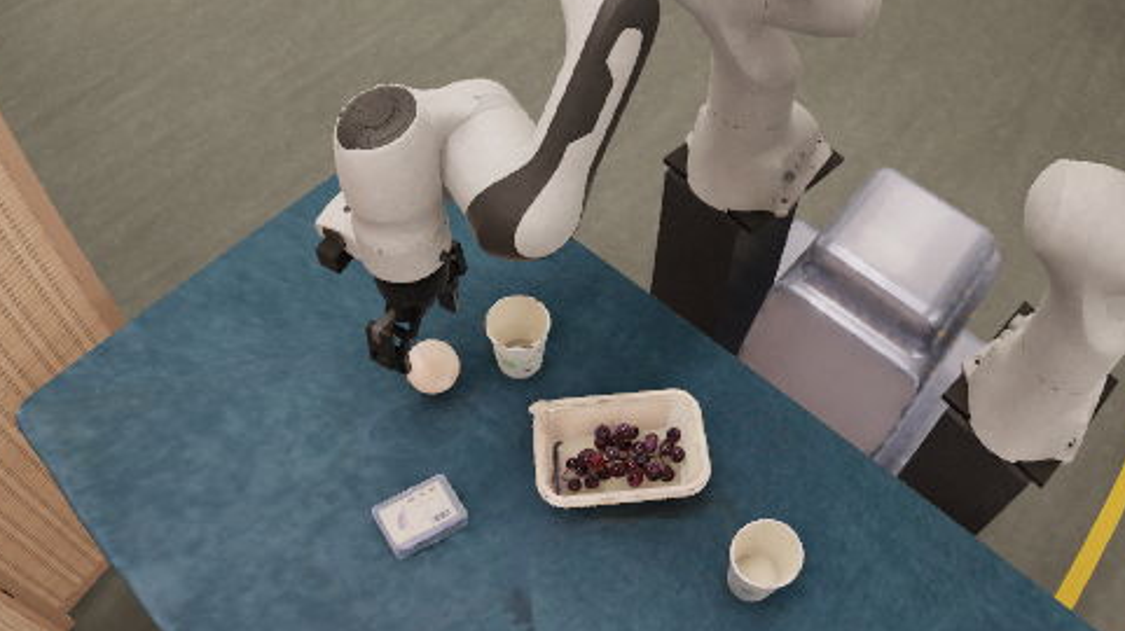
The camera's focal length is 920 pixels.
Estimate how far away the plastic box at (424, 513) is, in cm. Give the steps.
Actual span: about 8.7 cm
Opposite edges: (383, 535), (456, 497)
Apparent span = sqrt((456 - 383)^2 + (535 - 497)^2) = 82 px
Distance = focal length * actual span / apparent span = 920 * 8.7 / 82 = 97.6 cm
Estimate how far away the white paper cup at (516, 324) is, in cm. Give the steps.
Actual span: about 9.8 cm
Opposite edges: (516, 294), (516, 378)
Apparent span = 378 - 294 = 84 px
Distance = focal length * actual span / apparent span = 920 * 9.8 / 84 = 107.3 cm
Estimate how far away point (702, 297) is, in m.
1.337
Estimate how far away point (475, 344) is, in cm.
109.9
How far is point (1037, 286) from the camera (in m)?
1.895
